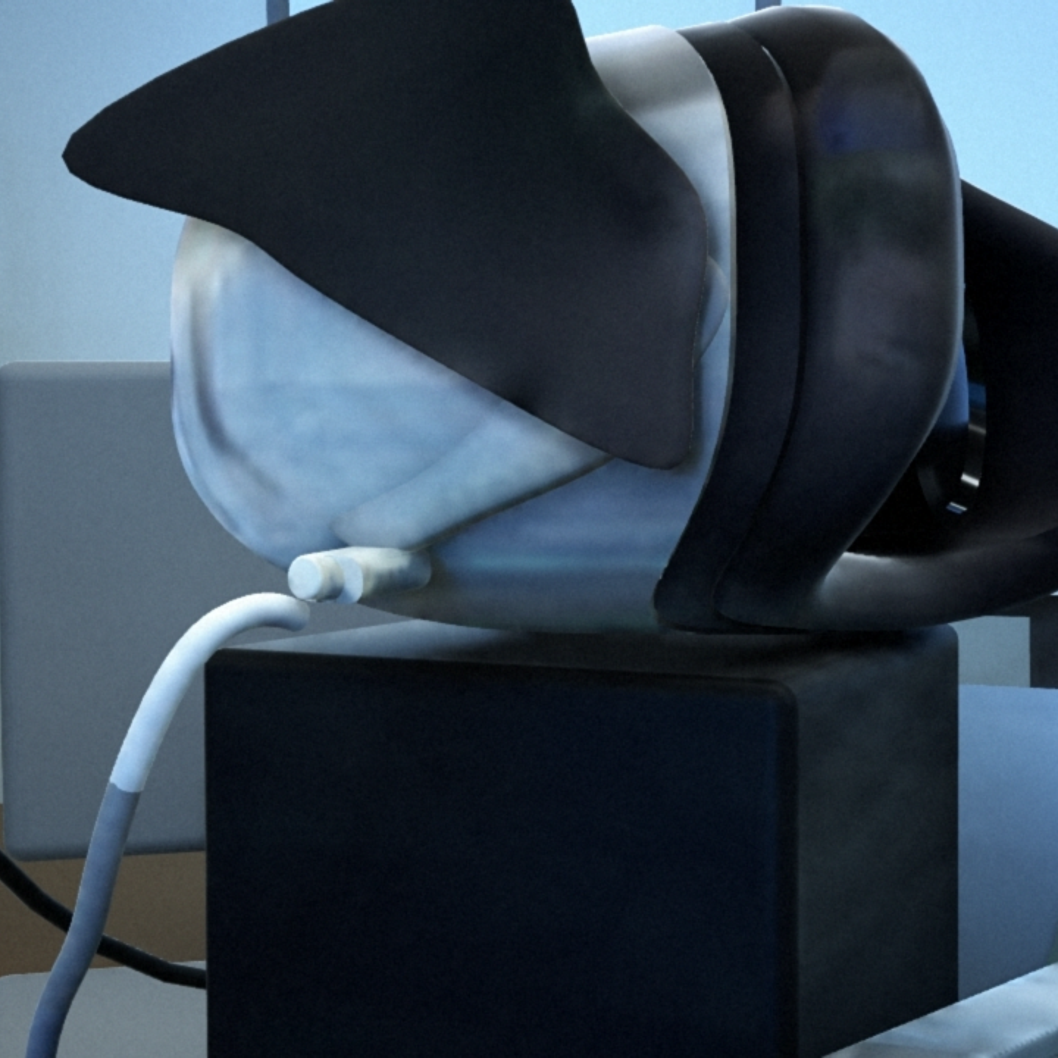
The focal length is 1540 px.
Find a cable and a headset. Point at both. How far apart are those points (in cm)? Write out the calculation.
Cable: pixel (110, 833), depth ≈ 18.5 cm
Headset: pixel (778, 381), depth ≈ 18.2 cm
Gap across the image ≈ 9.6 cm
Depth gap = 18.5 - 18.2 = 0.3 cm
Distance = √(gap across the image² + depth gap²) = √(9.6² + 0.3²) = 9.6 cm
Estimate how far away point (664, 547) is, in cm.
19.9
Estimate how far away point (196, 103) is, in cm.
21.8
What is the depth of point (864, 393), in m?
0.177
